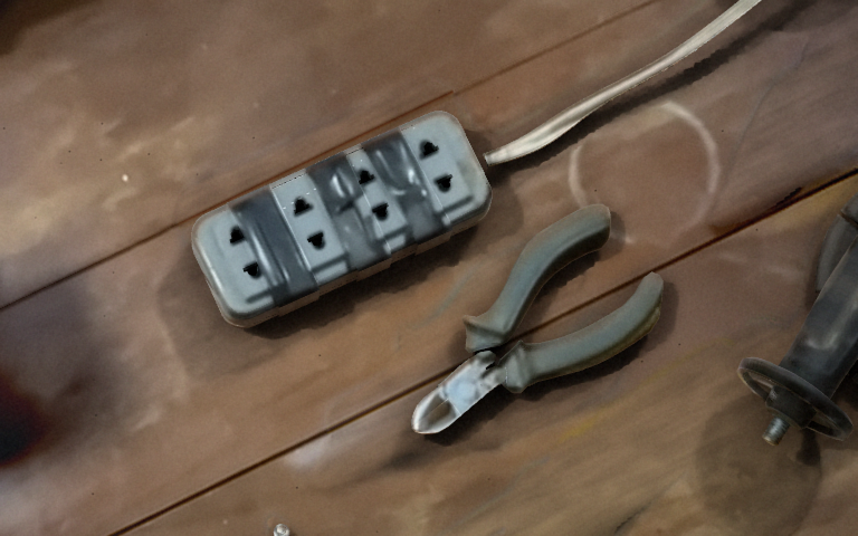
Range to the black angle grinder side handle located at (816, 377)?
1.32 m

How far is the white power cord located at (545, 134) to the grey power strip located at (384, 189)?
0.08 m

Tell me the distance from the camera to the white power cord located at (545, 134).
1.36 m

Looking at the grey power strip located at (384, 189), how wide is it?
0.05 m

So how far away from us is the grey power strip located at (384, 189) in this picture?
1.33 m

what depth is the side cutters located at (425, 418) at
1.33 m

